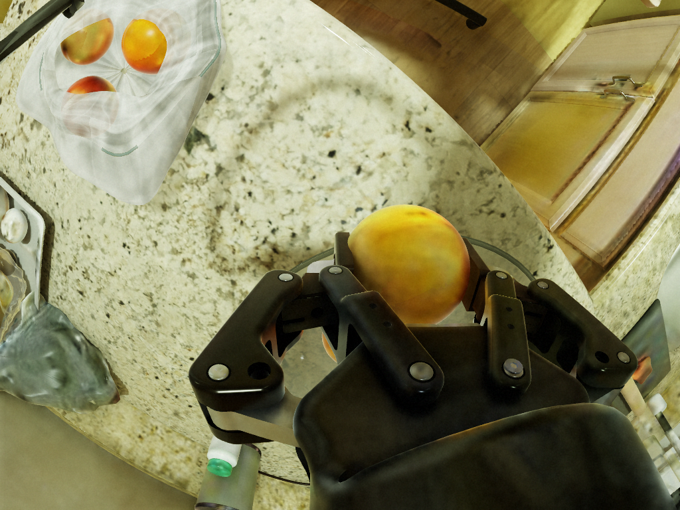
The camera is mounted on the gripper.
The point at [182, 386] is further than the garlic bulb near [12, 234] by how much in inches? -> 5.9
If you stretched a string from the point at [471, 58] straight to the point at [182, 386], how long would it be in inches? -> 51.7
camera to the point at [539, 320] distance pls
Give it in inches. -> 4.5
